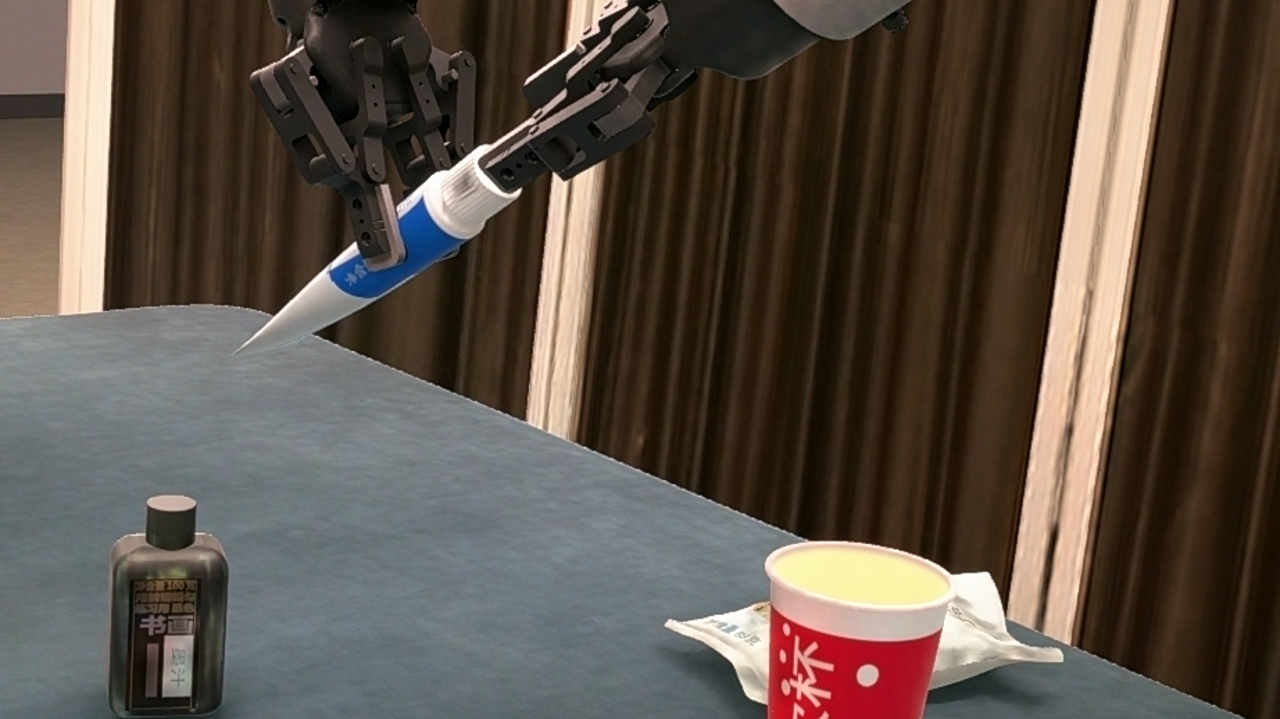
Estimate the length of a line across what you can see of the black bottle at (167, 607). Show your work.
Real size ≈ 5.0 cm
Edge pixels: (108, 605), (227, 609)
Apparent size = sqrt((227 - 108)^2 + (609 - 605)^2) = 119 px
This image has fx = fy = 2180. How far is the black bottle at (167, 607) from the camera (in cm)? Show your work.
Depth = focal length * real size / apparent size = 2180 * 5.0 / 119 = 91.6 cm
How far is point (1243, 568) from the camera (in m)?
1.553
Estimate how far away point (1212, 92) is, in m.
1.525
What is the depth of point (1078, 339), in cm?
160.3
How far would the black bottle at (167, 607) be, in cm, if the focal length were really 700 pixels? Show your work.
Depth = focal length * real size / apparent size = 700 * 5.0 / 119 = 29.4 cm
